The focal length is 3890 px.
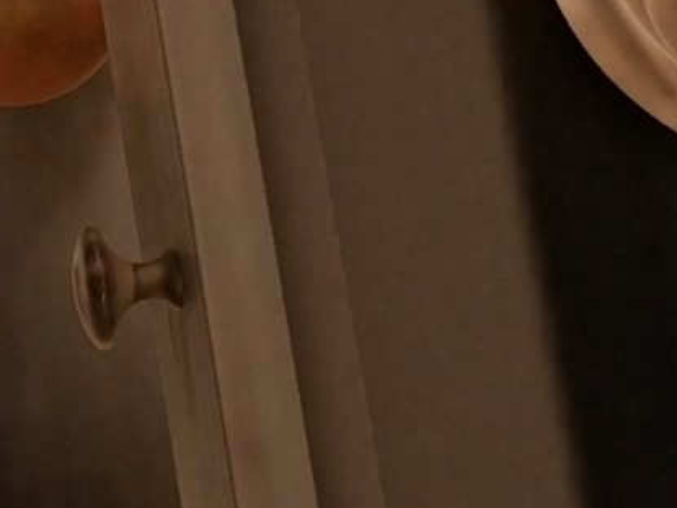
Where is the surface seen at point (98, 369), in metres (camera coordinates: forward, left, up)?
(1.272, 0.078, -0.038)

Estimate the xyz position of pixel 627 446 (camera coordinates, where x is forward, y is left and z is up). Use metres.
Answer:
(1.017, -0.075, -0.050)

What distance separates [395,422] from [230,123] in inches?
4.97

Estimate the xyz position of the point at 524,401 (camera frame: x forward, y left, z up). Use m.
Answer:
(1.019, -0.048, -0.038)

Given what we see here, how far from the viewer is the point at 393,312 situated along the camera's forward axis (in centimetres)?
102.3

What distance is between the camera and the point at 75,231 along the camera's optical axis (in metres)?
1.286

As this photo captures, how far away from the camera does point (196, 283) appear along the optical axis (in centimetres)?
91.8

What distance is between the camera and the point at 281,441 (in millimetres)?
897

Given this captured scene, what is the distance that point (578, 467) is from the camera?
1.014 m

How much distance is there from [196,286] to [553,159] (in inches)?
6.13

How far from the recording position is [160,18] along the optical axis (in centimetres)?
92.7

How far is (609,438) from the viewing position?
101.8cm

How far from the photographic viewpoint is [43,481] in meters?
1.259

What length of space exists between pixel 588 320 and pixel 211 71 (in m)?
0.154

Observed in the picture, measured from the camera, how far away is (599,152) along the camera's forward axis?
1.043 meters
